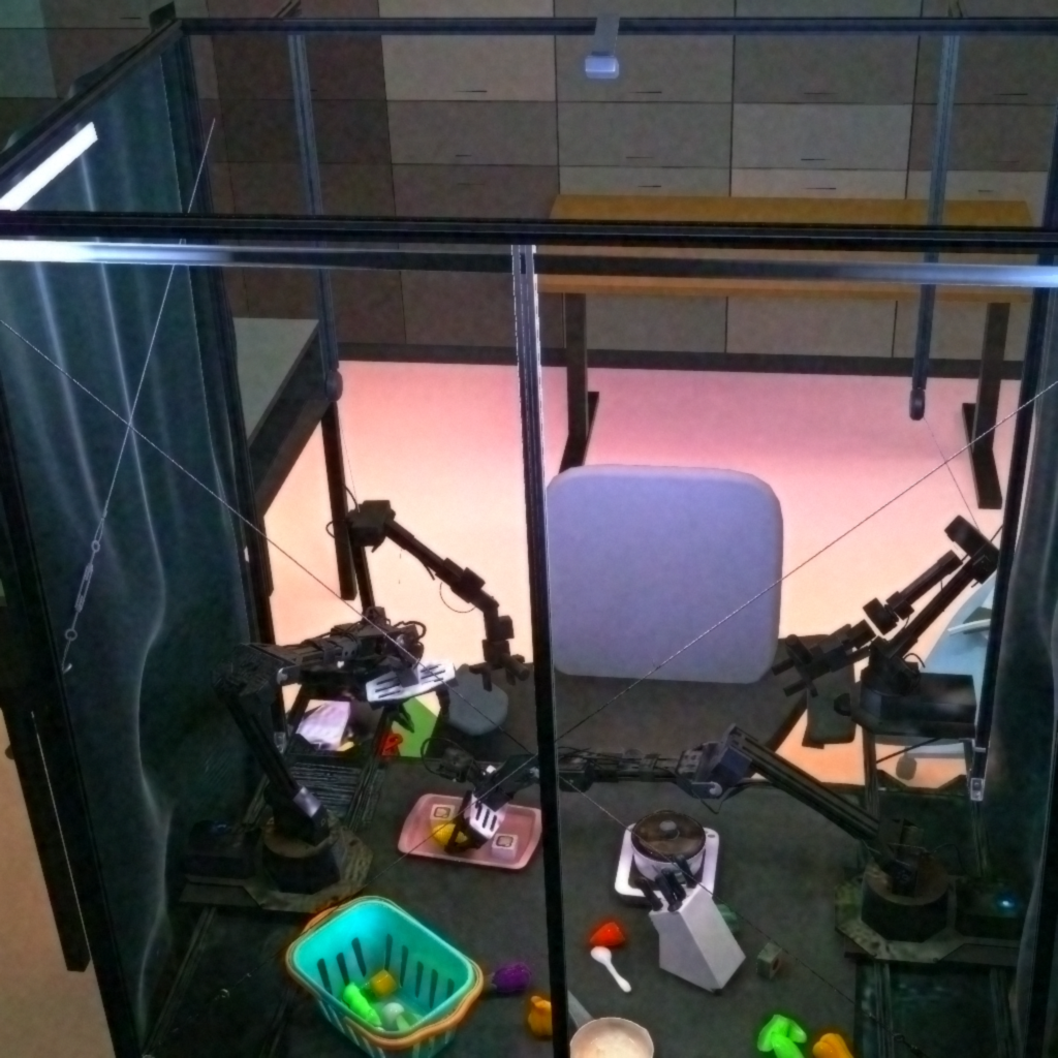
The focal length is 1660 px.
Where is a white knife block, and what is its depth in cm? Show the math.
Location: (688, 950)
Edge pixels: (673, 911), (718, 988)
Apparent size = √((718 − 673)² + (988 − 911)²) = 89 px
Real size ≈ 13.4 cm
Depth = focal length × real size ÷ apparent size = 1660 × 13.4 ÷ 89 = 249.9 cm
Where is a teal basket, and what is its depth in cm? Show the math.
Location: (370, 920)
Edge pixels: (342, 1032), (421, 924)
Apparent size = √((421 − 342)² + (1032 − 924)²) = 134 px
Real size ≈ 18.6 cm
Depth = focal length × real size ÷ apparent size = 1660 × 18.6 ÷ 134 = 230.4 cm
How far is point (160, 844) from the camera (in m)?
2.450
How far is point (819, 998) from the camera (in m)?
2.425
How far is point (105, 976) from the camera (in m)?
2.213
